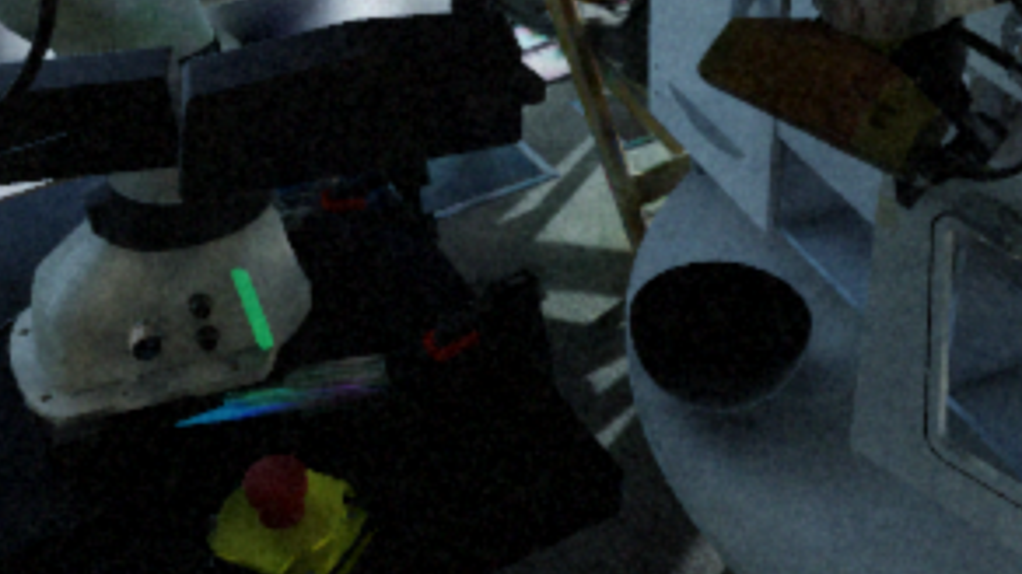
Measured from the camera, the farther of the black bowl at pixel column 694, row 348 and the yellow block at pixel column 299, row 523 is the black bowl.
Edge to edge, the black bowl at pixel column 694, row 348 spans sixteen centimetres.
